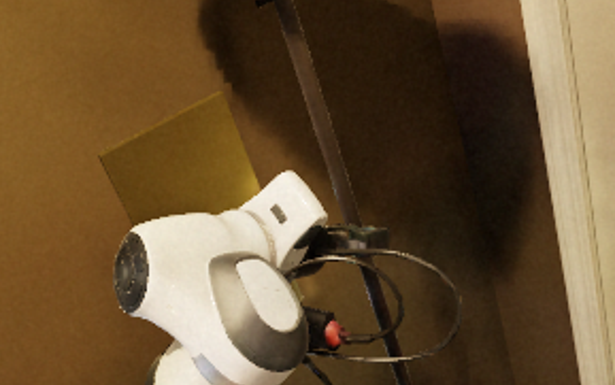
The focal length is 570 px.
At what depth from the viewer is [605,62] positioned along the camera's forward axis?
89.9 cm

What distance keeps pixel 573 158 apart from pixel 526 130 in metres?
0.09

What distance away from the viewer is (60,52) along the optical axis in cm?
69.5

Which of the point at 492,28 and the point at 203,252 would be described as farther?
the point at 492,28

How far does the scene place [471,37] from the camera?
1.05 m

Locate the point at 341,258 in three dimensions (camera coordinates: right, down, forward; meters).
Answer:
(0.029, 0.058, 0.496)

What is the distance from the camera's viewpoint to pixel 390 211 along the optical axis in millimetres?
1093

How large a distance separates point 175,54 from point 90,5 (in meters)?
0.13

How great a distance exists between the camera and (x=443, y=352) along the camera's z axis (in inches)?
49.39

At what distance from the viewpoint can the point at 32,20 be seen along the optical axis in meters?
0.67

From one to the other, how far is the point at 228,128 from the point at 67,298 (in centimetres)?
33.4

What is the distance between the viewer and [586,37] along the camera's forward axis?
0.90m

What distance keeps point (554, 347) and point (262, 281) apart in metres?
1.03

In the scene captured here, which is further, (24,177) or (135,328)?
(135,328)

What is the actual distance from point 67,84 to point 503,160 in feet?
2.66

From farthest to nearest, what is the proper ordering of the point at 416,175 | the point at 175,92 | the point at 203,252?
the point at 416,175 → the point at 175,92 → the point at 203,252

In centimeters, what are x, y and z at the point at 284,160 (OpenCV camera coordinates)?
(-4.0, -5.1, 92.7)

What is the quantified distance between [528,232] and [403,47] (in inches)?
17.80

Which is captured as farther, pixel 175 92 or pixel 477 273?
pixel 477 273

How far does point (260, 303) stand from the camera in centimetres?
44.8

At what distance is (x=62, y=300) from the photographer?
2.412 feet

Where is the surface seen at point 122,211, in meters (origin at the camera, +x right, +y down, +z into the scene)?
(-0.260, 0.027, 0.770)

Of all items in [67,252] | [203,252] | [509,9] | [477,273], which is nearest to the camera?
[203,252]
